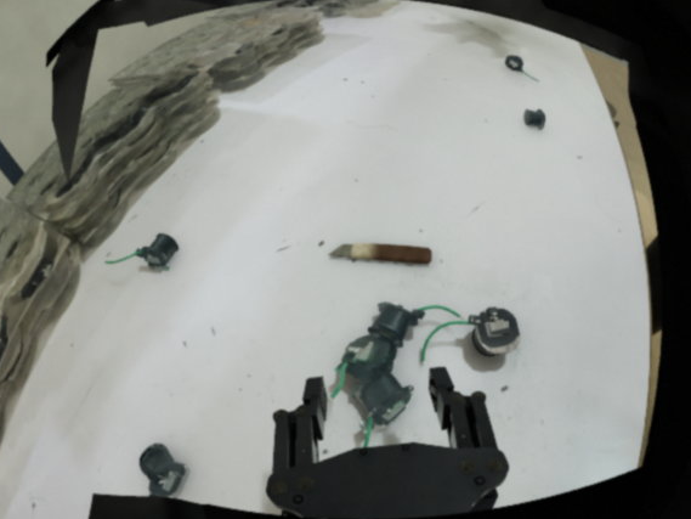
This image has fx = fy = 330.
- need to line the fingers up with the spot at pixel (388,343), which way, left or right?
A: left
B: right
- B
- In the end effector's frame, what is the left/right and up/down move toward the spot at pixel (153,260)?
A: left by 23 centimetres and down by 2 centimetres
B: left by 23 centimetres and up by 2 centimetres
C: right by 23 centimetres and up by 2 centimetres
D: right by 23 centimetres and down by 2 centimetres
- B
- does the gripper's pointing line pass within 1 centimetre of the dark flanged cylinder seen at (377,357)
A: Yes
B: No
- B
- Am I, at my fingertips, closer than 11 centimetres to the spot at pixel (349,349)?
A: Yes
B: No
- A
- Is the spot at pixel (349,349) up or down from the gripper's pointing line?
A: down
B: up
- A
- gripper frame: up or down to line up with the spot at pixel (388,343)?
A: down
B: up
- A
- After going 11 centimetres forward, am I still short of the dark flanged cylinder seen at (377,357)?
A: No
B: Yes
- A
